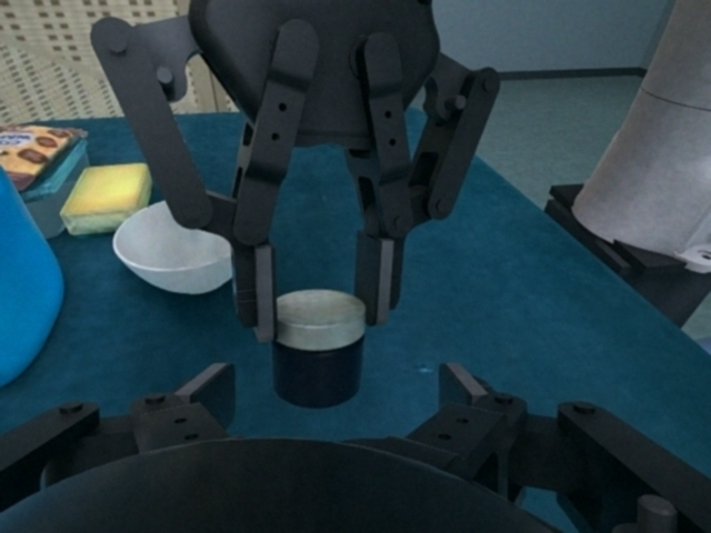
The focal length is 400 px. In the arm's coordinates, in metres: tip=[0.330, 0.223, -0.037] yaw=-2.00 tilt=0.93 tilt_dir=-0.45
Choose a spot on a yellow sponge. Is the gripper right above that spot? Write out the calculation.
Yellow sponge: at (92, 194)
Where the gripper would land: (337, 397)
Error right in the image ≈ -0.270 m
Error up in the image ≈ 0.288 m
Image right, in the arm's axes = (cos(yaw), sin(yaw)) = (cos(-2.00), sin(-2.00)) = (-0.416, -0.909)
Image up, in the arm's axes = (-sin(yaw), cos(yaw)) = (0.909, -0.416)
Move = error right × image right + error up × image up = -0.270 × (-0.416, -0.909) + 0.288 × (0.909, -0.416) = (0.374, 0.126) m
New position = tip + move = (0.330, 0.223) + (0.374, 0.126) = (0.704, 0.349) m
Length of the move = √(0.374² + 0.126²) = 0.395 m
Lined up (within 0.02 m)? 0.395 ≥ 0.02, so no
